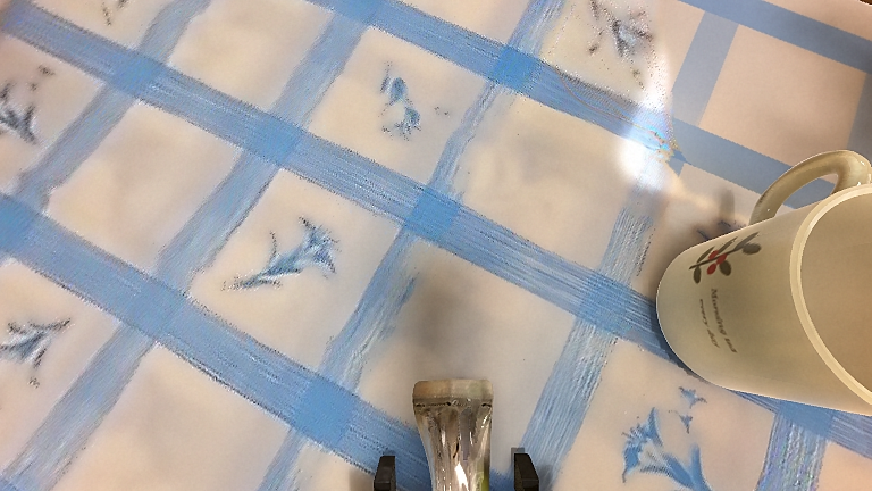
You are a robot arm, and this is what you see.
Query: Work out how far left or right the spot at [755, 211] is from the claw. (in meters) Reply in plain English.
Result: The side offset from the fingertips to the spot at [755, 211] works out to 0.155 m to the right.
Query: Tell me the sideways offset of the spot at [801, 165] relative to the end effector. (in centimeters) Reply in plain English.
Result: To be in line with the spot at [801, 165], the fingertips should slide 16.0 cm to the right.
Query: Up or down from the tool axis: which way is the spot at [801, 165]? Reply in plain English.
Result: In gripper coordinates, the vertical direction toward the spot at [801, 165] is up.
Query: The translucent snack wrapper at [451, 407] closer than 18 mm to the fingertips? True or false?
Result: False
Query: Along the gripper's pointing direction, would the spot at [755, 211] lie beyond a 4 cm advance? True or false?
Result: False
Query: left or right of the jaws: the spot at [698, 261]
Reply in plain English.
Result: Aligning the TCP with the spot at [698, 261] requires a shift to the right.
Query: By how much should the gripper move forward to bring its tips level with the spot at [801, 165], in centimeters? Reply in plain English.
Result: Counting only the direction the gripper points, the spot at [801, 165] is ahead of the jaw tips by 1.2 cm.
